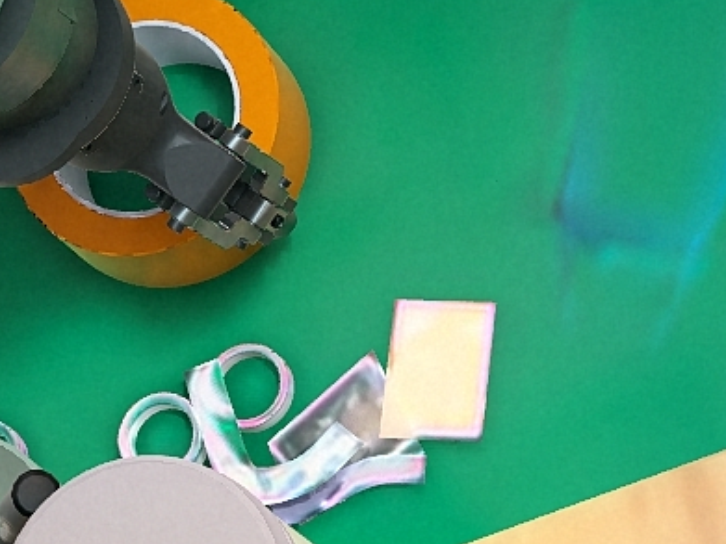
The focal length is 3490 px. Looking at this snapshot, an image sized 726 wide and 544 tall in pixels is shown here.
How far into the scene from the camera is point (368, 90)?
1.360 metres

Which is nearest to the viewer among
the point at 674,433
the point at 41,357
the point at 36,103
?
the point at 36,103

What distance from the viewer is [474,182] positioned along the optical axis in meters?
1.336

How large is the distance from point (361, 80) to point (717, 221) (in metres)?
0.156

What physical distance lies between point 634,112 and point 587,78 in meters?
0.024

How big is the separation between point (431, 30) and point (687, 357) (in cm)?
17.1

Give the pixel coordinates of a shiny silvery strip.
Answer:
(346,414)

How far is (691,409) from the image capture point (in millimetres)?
1284

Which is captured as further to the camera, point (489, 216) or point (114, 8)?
point (489, 216)

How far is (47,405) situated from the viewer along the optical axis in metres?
1.359

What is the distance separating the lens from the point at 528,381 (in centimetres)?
130.6

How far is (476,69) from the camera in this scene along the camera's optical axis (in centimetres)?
135.0

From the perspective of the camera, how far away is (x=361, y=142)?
1.355 meters

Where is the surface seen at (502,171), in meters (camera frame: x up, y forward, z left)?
(0.038, 1.334, -0.053)

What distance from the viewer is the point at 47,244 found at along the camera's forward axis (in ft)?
4.528

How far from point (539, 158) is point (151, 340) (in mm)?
167

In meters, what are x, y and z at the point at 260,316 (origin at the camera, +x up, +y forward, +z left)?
(-0.017, 1.344, 0.039)

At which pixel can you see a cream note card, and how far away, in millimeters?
(427, 336), 1319 millimeters

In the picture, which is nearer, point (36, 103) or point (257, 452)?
point (36, 103)
